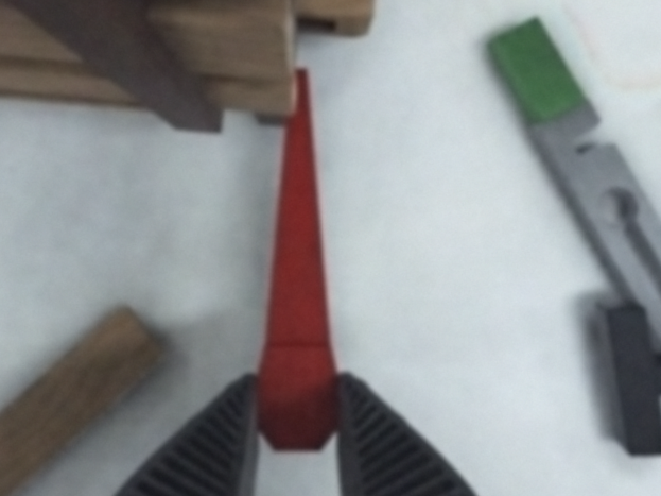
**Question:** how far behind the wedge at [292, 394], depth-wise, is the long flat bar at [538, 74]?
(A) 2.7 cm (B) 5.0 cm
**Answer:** A

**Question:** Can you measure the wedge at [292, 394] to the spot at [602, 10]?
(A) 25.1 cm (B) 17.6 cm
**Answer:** B

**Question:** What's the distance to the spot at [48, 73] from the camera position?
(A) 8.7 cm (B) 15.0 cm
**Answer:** A

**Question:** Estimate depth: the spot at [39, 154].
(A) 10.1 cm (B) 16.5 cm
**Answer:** B

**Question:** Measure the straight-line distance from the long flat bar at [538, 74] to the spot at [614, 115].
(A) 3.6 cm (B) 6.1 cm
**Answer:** A

